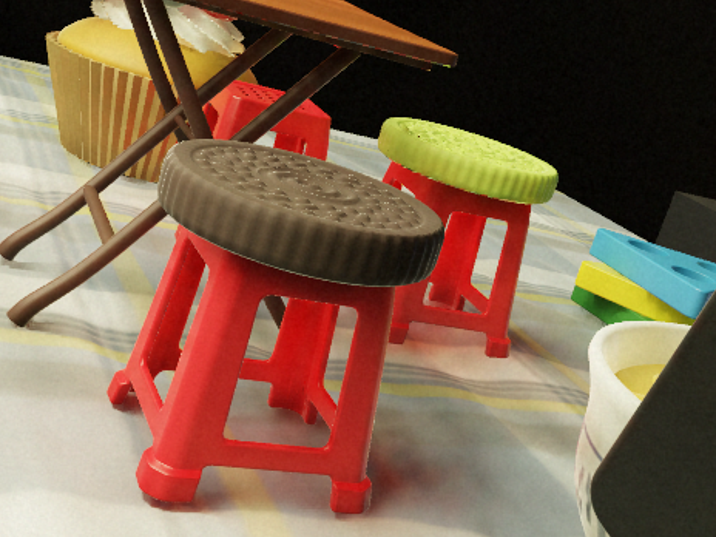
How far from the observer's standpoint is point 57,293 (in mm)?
217

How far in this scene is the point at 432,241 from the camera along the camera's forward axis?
170mm

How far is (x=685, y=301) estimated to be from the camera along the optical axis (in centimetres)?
31.2

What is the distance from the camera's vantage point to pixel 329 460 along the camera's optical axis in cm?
18.0

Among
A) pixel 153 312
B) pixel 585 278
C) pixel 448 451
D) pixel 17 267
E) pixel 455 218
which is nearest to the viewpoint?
pixel 153 312

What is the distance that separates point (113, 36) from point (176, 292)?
15.9cm

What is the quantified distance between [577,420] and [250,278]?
0.375 ft

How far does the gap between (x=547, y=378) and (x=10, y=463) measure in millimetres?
146

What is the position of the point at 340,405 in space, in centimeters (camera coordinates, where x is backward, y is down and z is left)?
(-17.9, 2.2, 0.3)

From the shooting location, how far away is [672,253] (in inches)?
13.62

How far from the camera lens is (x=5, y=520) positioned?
0.157m

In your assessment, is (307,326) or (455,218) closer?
(307,326)

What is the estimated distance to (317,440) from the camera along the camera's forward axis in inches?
8.15

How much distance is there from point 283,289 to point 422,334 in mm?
121

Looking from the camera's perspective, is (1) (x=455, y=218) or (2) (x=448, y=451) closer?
(2) (x=448, y=451)

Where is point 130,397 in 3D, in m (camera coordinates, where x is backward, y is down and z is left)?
(-0.203, 0.023, 0.041)

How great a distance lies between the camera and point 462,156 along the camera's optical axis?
0.840 ft
